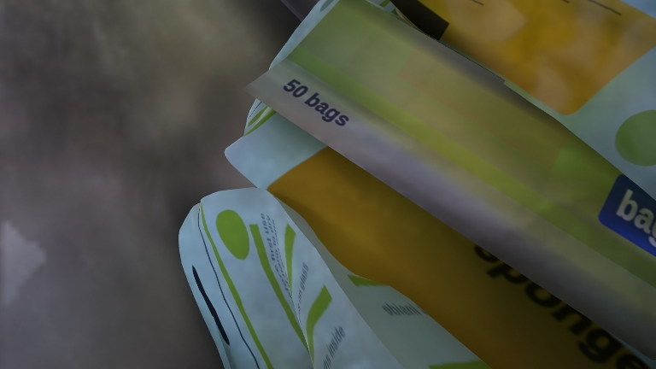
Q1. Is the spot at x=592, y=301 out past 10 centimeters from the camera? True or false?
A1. True.

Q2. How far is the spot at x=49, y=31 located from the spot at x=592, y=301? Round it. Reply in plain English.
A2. My estimate is 42 centimeters.

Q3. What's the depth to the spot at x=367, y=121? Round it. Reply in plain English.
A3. 29 centimeters from the camera.

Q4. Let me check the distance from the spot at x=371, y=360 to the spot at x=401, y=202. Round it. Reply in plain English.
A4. Approximately 8 centimeters.

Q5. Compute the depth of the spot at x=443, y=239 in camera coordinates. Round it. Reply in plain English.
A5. It's 30 centimeters away.

